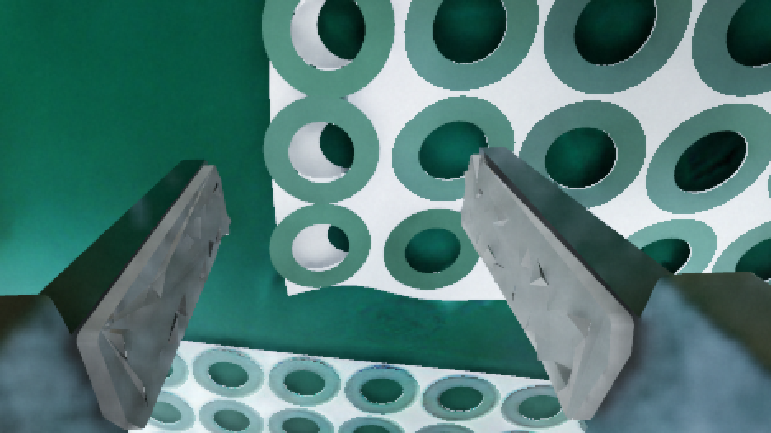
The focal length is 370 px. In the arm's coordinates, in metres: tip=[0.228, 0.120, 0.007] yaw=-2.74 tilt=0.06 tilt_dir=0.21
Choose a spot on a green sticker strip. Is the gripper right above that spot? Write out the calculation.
Green sticker strip: at (330, 414)
Where the gripper would land: (347, 134)
Gap right in the image ≈ -0.013 m
Gap up in the image ≈ -0.137 m
Image right, in the arm's axes = (cos(yaw), sin(yaw)) = (cos(-2.74), sin(-2.74)) = (-0.920, -0.391)
Image up, in the arm's axes = (-sin(yaw), cos(yaw)) = (0.391, -0.920)
Move = gap right × image right + gap up × image up = -0.013 × (-0.920, -0.391) + (-0.137) × (0.391, -0.920) = (-0.042, 0.131) m
Target = tip + move = (0.228, 0.120) + (-0.042, 0.131) = (0.186, 0.251) m
Distance to move = √((-0.042)² + 0.131²) = 0.138 m
Lined up (within 0.02 m)? 0.138 ≥ 0.02, so no
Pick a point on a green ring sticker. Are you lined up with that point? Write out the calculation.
Green ring sticker: at (313, 193)
Where the gripper would land: (347, 134)
Gap right in the image ≈ -0.011 m
Gap up in the image ≈ -0.018 m
Image right, in the arm's axes = (cos(yaw), sin(yaw)) = (cos(-2.74), sin(-2.74)) = (-0.920, -0.391)
Image up, in the arm's axes = (-sin(yaw), cos(yaw)) = (0.391, -0.920)
Move = gap right × image right + gap up × image up = -0.011 × (-0.920, -0.391) + (-0.018) × (0.391, -0.920) = (0.003, 0.021) m
Target = tip + move = (0.228, 0.120) + (0.003, 0.021) = (0.231, 0.141) m
Distance to move = √(0.003² + 0.021²) = 0.021 m
Lined up (within 0.02 m)? 0.021 ≥ 0.02, so no
